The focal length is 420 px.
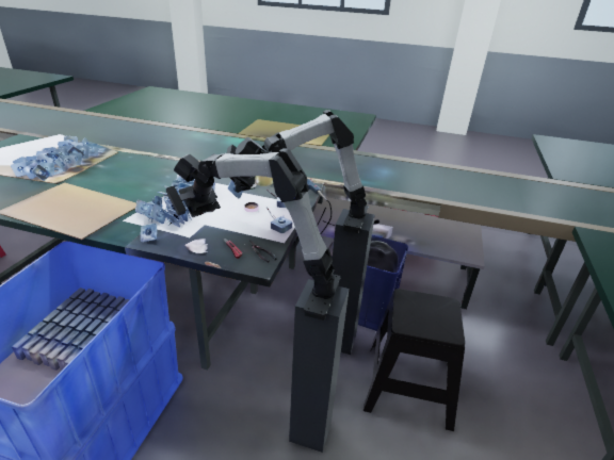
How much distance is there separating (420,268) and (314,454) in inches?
55.86

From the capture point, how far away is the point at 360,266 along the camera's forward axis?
5.880 ft

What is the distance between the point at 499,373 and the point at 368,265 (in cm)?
80.7

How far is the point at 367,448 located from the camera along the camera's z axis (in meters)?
1.679

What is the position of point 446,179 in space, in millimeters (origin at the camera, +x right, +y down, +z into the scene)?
(708, -258, 2151)

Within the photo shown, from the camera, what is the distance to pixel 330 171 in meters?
2.161

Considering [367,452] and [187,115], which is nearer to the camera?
[367,452]

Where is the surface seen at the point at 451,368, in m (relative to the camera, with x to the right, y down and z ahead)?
(0.559, 0.539, 1.637)

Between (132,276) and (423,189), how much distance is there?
4.488 ft

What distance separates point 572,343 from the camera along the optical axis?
2.058 m

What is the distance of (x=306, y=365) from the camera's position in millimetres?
1423

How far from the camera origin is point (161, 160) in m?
2.176

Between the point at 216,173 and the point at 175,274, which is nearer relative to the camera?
the point at 216,173

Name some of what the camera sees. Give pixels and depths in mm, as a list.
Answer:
- blue-grey square plates [63,160]: 2018 mm
- blue plastic crate [138,405]: 1582 mm
- black stool [431,316]: 1704 mm
- tan cardboard sheet [61,204]: 1731 mm

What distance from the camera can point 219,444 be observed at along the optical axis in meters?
1.661

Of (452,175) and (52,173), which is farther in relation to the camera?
(452,175)

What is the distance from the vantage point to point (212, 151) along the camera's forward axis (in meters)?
2.314

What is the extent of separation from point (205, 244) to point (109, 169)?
859 mm
